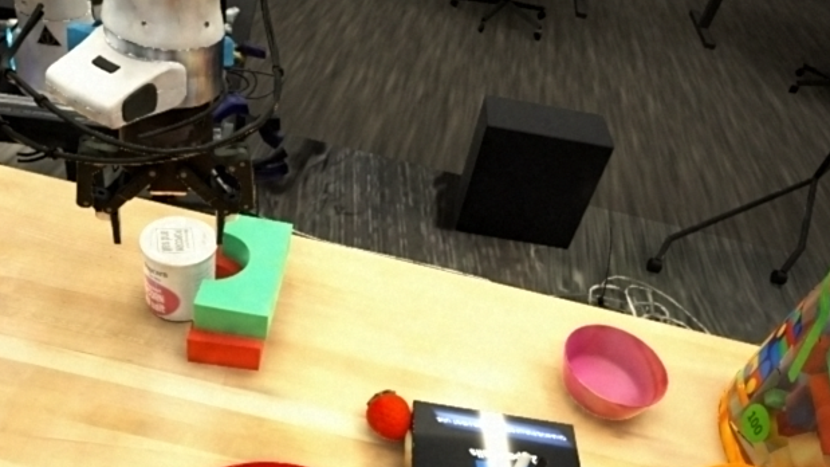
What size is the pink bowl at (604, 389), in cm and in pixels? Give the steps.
Real size ≈ 11.7 cm
Opposite edges: (564, 350), (661, 398)
Size in pixels = sqrt((661 - 564)^2 + (398 - 350)^2) = 108 px
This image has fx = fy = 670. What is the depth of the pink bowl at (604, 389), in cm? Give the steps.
Depth = focal length * real size / size in pixels = 670 * 11.7 / 108 = 72.6 cm
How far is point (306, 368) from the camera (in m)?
0.73
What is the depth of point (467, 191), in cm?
250.1
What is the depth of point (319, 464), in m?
0.65
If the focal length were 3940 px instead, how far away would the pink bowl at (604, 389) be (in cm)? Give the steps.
Depth = focal length * real size / size in pixels = 3940 * 11.7 / 108 = 426.8 cm
